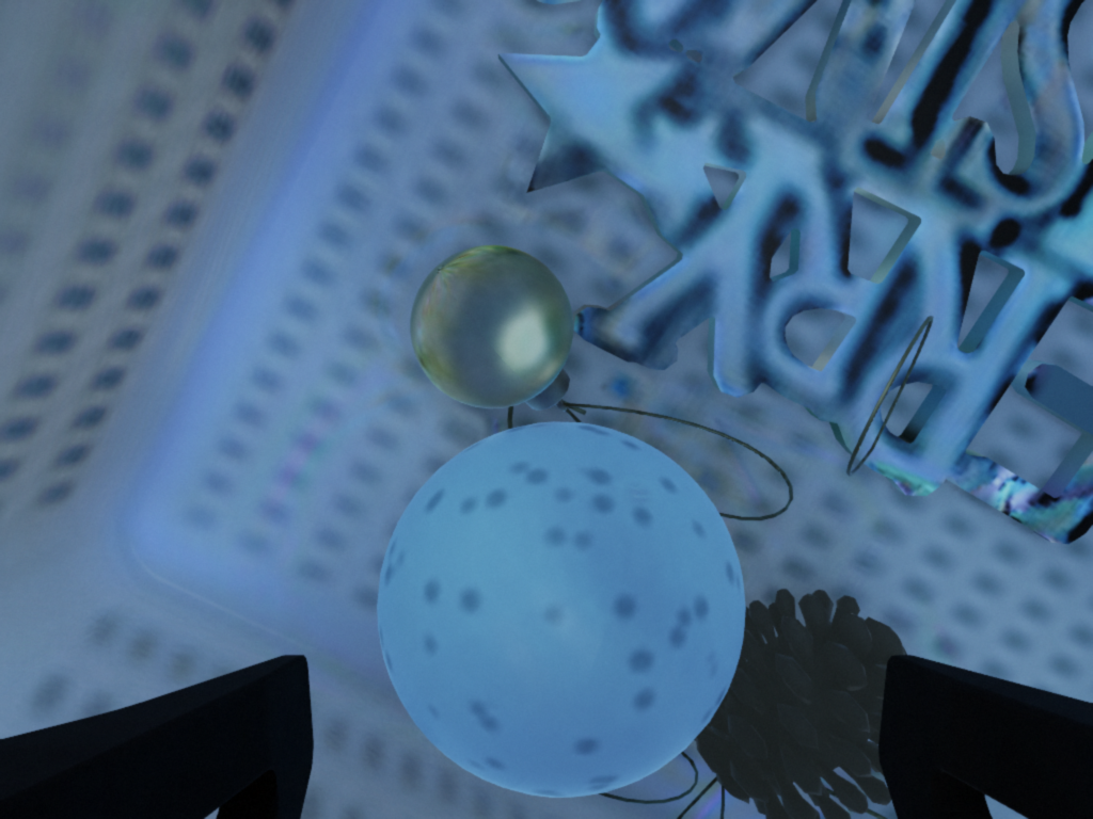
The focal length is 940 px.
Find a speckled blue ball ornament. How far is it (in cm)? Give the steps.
Pixel: (506, 606)
Edges: (513, 790), (609, 428)
Size in the image = √((609 - 513)² + (790 - 428)²) = 375 px
Physical size ≈ 5.4 cm
Distance = focal length · physical size / size in the image = 940 · 5.4 / 375 = 13.5 cm
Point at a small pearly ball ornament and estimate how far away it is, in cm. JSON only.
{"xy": [487, 324], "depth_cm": 14.6}
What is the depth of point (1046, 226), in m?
0.167
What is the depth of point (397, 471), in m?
0.178
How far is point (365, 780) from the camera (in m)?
0.167
